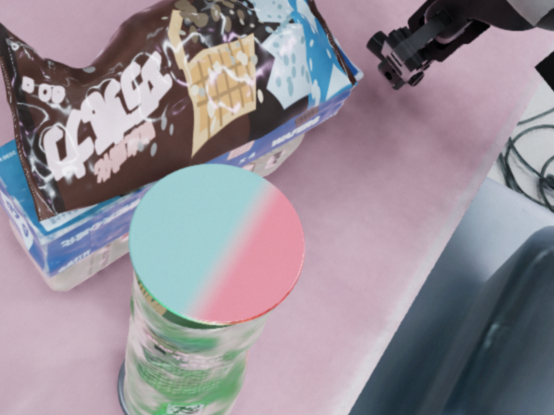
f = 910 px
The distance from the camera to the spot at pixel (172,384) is 43.3 centimeters.
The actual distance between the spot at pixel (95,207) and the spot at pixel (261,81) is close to 10.7 centimeters.
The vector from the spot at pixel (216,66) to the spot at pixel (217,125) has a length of 3.0 centimeters.
